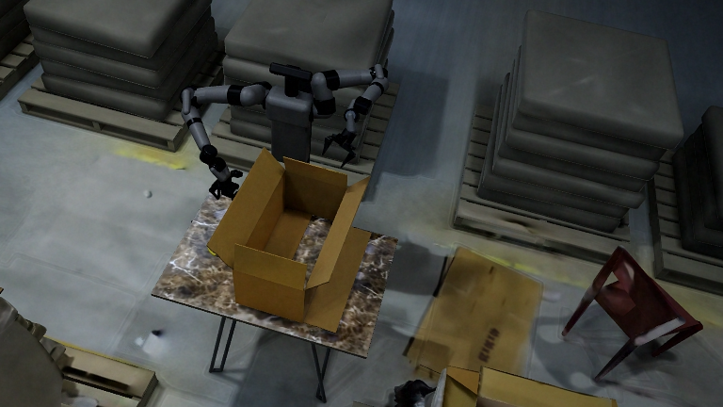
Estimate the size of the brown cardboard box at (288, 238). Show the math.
Actual span ≈ 63.4 cm
Edge pixels: (266, 312), (311, 165)
Span in pixels = √((311 − 266)² + (312 − 165)²) = 154 px
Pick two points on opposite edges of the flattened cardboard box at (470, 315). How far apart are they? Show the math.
Actual span ≈ 55.0 cm
Edge pixels: (436, 305), (530, 333)
Span in pixels = √((530 − 436)² + (333 − 305)²) = 98 px
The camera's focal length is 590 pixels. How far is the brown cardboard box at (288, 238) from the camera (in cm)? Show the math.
Distance from the camera = focal length × actual span / span in pixels = 590 × 63.4 / 154 = 242.9 cm
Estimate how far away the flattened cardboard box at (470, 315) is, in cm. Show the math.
Distance from the camera = focal length × actual span / span in pixels = 590 × 55.0 / 98 = 331.1 cm
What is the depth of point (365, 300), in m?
2.500
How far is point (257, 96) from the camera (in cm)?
247.9
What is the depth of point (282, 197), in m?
2.668
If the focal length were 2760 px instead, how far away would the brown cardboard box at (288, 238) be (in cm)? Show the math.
Distance from the camera = focal length × actual span / span in pixels = 2760 × 63.4 / 154 = 1136.3 cm
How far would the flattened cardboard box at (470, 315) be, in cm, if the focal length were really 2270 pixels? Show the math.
Distance from the camera = focal length × actual span / span in pixels = 2270 × 55.0 / 98 = 1274.0 cm
